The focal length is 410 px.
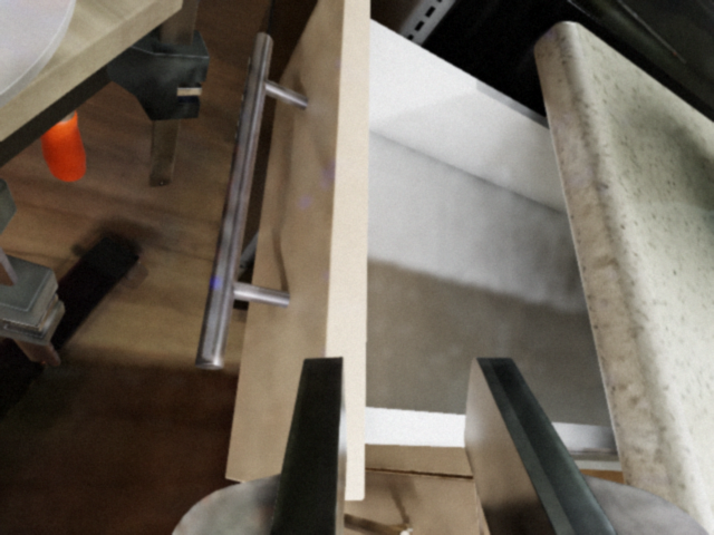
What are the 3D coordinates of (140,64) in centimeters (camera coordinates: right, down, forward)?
(-12.4, -11.7, 23.6)

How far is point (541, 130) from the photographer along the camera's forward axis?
345mm

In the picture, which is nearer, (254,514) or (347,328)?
(254,514)

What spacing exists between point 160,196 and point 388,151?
81.1 centimetres

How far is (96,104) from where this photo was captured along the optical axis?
98.9 centimetres

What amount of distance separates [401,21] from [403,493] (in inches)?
16.30

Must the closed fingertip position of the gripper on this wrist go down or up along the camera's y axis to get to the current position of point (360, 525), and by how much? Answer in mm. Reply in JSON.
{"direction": "down", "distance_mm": 211}

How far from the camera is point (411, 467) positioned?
392mm

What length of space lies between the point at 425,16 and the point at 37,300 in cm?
30.9

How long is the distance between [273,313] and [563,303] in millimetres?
303

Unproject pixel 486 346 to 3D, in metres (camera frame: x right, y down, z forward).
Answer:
(0.103, 0.062, 0.327)

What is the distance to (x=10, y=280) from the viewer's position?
16.3cm

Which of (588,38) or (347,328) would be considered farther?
(588,38)

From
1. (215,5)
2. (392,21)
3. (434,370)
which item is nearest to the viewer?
(434,370)

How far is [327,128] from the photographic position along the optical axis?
0.692ft

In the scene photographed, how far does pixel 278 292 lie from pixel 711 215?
31.8 centimetres

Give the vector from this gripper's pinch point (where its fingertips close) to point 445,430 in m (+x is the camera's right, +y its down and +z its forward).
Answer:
(0.031, 0.048, 0.107)

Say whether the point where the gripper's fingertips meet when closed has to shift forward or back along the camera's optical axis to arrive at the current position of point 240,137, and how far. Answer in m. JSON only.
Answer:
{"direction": "forward", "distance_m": 0.143}

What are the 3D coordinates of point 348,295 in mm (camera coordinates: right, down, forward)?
(-3, 12, 167)

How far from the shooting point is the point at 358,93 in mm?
215

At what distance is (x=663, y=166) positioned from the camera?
0.289 meters

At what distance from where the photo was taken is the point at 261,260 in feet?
0.895

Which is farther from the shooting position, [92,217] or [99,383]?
[92,217]

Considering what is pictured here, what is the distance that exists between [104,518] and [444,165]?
0.839m

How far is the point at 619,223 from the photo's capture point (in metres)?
0.232

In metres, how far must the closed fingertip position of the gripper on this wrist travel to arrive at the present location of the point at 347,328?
0.083

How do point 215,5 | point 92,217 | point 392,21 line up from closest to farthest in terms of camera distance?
point 392,21 → point 92,217 → point 215,5
